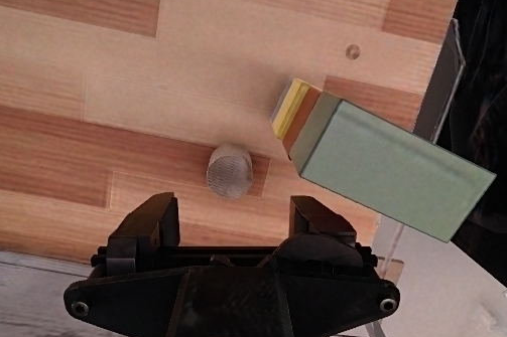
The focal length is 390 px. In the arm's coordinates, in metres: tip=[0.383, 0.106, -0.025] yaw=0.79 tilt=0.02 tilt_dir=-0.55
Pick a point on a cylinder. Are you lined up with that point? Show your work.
Cylinder: pixel (221, 168)
Spot straight below the gripper: (235, 176)
Error right in the image: about -0.009 m
Error up in the image: about 0.005 m
Image right, in the arm's axes = (cos(yaw), sin(yaw)) = (cos(0.79), sin(0.79)) = (0.704, 0.710)
Image up, in the arm's axes = (-sin(yaw), cos(yaw)) = (-0.710, 0.704)
Move = error right * image right + error up * image up = -0.009 * (0.704, 0.710) + 0.005 * (-0.710, 0.704) = (-0.010, -0.003) m
Goal = tip + move = (0.383, 0.106) + (-0.010, -0.003) = (0.373, 0.103) m
Distance to move = sqrt((-0.010)^2 + (-0.003)^2) = 0.010 m
Lined up (within 0.02 m)? 0.010 < 0.02, so yes
